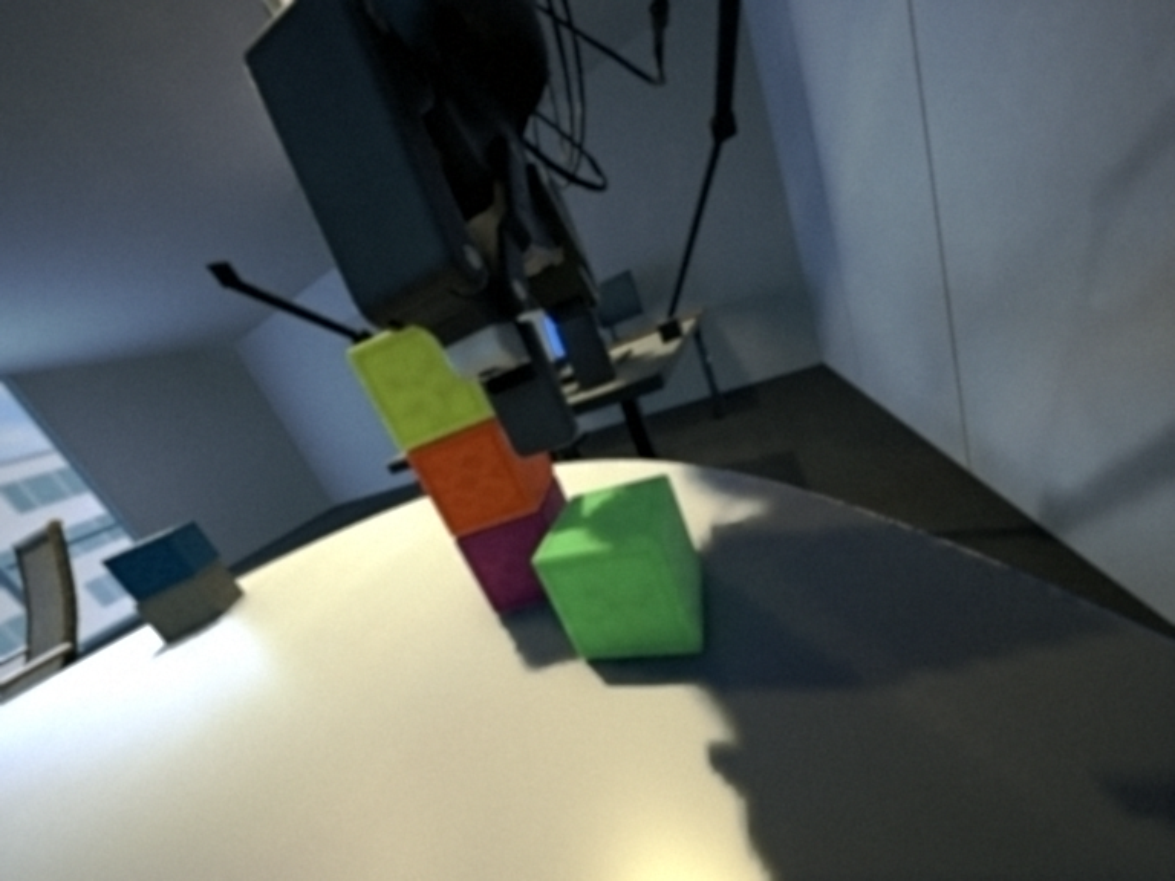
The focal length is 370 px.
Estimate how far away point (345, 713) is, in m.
0.188
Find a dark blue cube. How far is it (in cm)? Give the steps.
Pixel: (175, 554)
Edge pixels: (149, 537), (173, 585)
Apparent span = √((173 - 149)² + (585 - 537)²) = 54 px
True span ≈ 5.5 cm
Depth = focal length · true span / apparent span = 370 · 5.5 / 54 = 37.7 cm
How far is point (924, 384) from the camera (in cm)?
131.8
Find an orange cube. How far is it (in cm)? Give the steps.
Pixel: (470, 500)
Edge pixels: (465, 426), (503, 521)
Apparent span = √((503 - 465)² + (521 - 426)²) = 102 px
True span ≈ 5.3 cm
Depth = focal length · true span / apparent span = 370 · 5.3 / 102 = 19.2 cm
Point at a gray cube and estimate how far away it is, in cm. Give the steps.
Pixel: (202, 591)
Edge pixels: (179, 582), (203, 627)
Apparent span = √((203 - 179)² + (627 - 582)²) = 51 px
True span ≈ 5.5 cm
Depth = focal length · true span / apparent span = 370 · 5.5 / 51 = 39.9 cm
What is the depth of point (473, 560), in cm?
20.3
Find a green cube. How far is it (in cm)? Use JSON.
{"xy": [597, 546], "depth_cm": 13.7}
